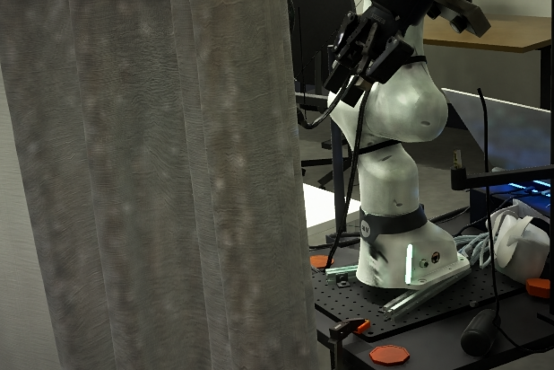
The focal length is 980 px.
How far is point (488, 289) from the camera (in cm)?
189.2
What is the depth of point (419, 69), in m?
1.74
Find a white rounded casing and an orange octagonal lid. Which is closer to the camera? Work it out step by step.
White rounded casing: pixel (524, 255), depth ≈ 187.1 cm
Orange octagonal lid: pixel (385, 356), depth ≈ 168.8 cm
Depths: 168.8 < 187.1
Closer to the camera: orange octagonal lid
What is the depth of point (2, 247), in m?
2.09
